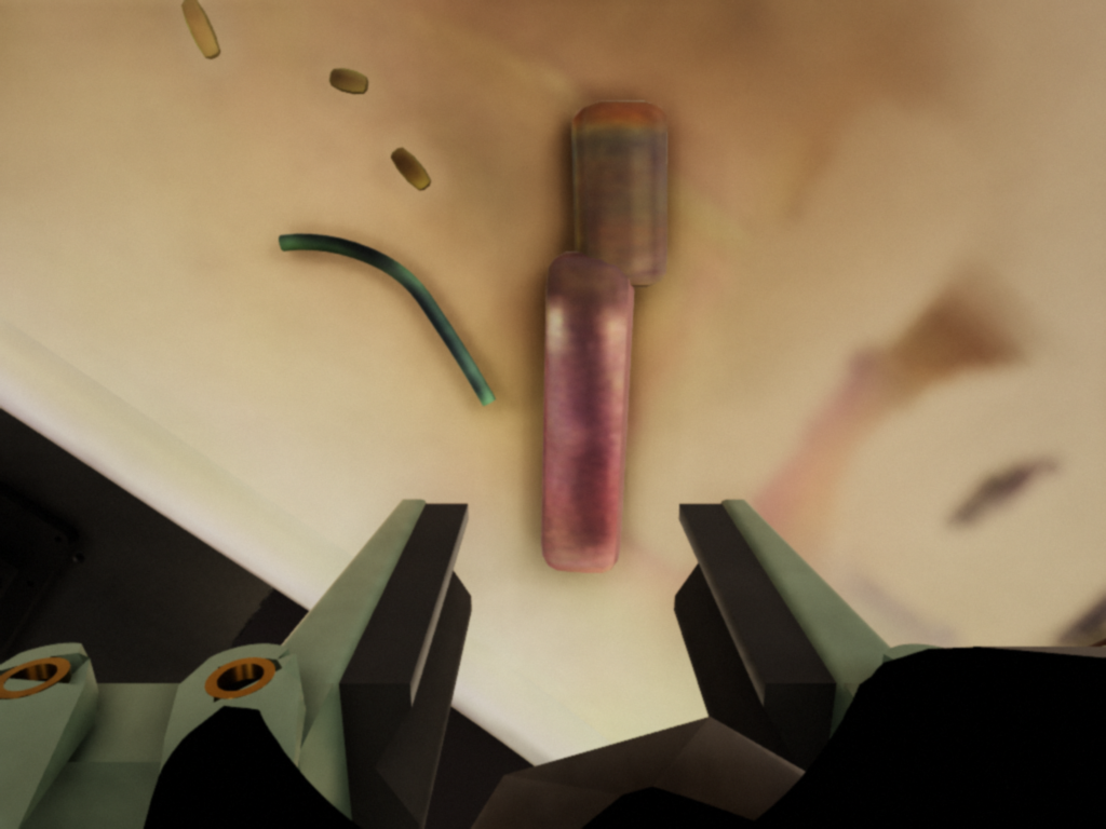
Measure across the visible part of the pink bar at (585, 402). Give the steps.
Real span ≈ 9.9 cm
Edge pixels: (558, 570), (634, 100)
Apparent span = sqrt((634 - 558)^2 + (570 - 100)^2) = 476 px
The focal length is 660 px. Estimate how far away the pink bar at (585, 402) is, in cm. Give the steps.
Distance = focal length * real span / apparent span = 660 * 9.9 / 476 = 13.7 cm
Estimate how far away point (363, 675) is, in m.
0.071
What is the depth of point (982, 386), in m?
0.149
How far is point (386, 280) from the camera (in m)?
0.144
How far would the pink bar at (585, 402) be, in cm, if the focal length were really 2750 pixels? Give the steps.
Distance = focal length * real span / apparent span = 2750 * 9.9 / 476 = 57.2 cm
